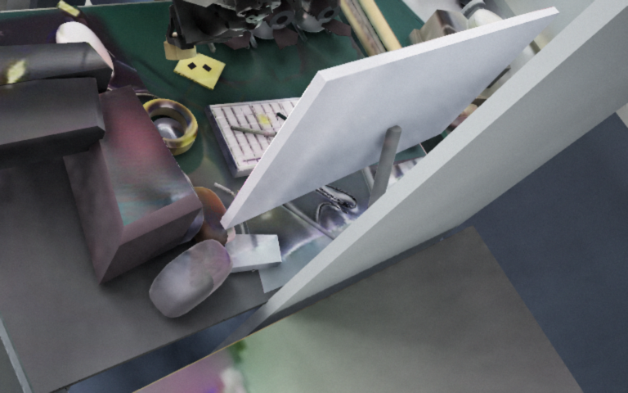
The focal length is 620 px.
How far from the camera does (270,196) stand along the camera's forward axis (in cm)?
91.5

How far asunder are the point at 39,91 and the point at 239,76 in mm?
470

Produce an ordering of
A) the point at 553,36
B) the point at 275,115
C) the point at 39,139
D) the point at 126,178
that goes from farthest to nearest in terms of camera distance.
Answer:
the point at 553,36
the point at 275,115
the point at 126,178
the point at 39,139

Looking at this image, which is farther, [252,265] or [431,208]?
[252,265]

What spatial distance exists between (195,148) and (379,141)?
0.999 ft

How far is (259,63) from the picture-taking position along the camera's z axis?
1217mm

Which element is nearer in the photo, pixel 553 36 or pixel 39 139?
pixel 39 139

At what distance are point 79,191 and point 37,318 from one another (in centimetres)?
17.6

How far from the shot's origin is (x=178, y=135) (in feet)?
3.401

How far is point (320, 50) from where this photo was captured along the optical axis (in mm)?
1323

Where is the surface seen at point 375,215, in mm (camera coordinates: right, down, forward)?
(73, 23, 736)

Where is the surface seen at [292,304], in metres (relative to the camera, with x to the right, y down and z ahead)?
(-0.035, 0.174, 1.002)

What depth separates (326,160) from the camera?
0.933 metres

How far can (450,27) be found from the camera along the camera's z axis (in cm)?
134.6

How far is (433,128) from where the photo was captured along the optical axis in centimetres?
119.1

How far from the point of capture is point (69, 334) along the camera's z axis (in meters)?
0.802

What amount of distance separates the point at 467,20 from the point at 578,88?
785 mm

